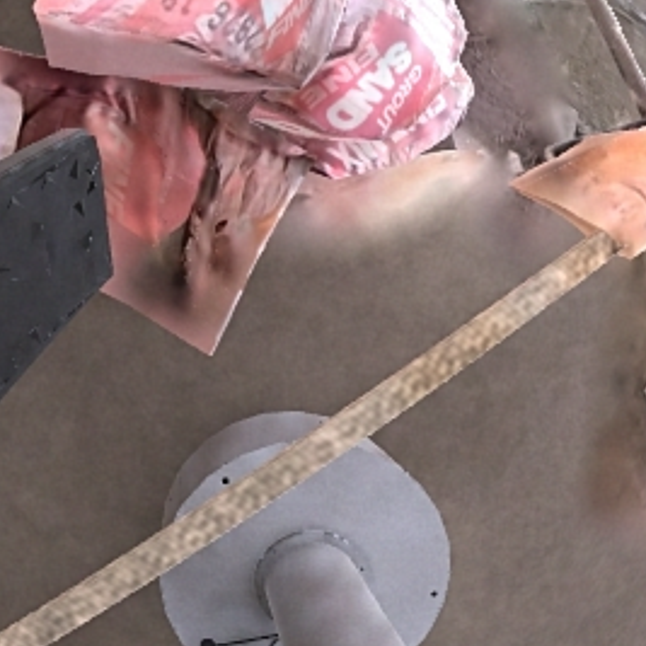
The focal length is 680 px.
Q: What's the depth of the spot at pixel (x=323, y=509) in this frame? Roughly is fine.
A: I'd estimate 1.12 meters.
Q: Find the distance between the spot at pixel (x=400, y=589) and the camera. Roughly is fine.
A: I'd say 1.16 meters.
Q: Checking: how far is the spot at pixel (x=264, y=231) from my camera right now? Roughly is fine.
A: 1.10 meters, roughly.
